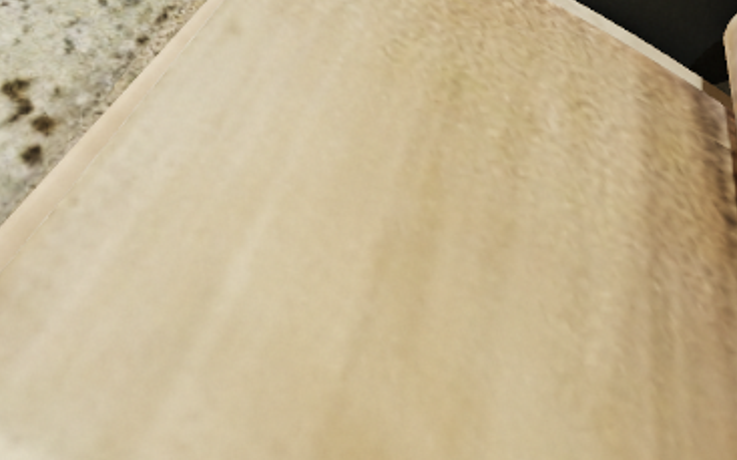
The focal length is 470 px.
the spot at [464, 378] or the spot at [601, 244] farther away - the spot at [601, 244]
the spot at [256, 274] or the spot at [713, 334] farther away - the spot at [713, 334]
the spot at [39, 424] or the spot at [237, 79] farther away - the spot at [237, 79]
